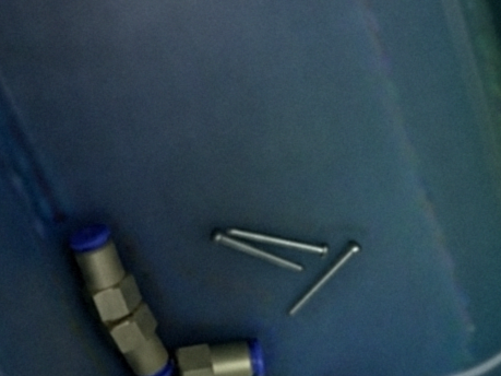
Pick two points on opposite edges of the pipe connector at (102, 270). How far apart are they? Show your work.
Actual size ≈ 2.9 cm
Edges: (85, 227), (121, 317)
Size in pixels = sqrt((121 - 85)^2 + (317 - 227)^2) = 97 px
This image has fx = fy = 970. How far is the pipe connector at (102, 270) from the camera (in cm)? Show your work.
Depth = focal length * actual size / size in pixels = 970 * 2.9 / 97 = 29.0 cm
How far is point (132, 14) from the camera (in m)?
0.28
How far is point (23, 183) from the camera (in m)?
0.29
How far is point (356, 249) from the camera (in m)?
0.30
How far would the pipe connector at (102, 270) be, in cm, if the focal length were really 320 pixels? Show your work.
Depth = focal length * actual size / size in pixels = 320 * 2.9 / 97 = 9.6 cm
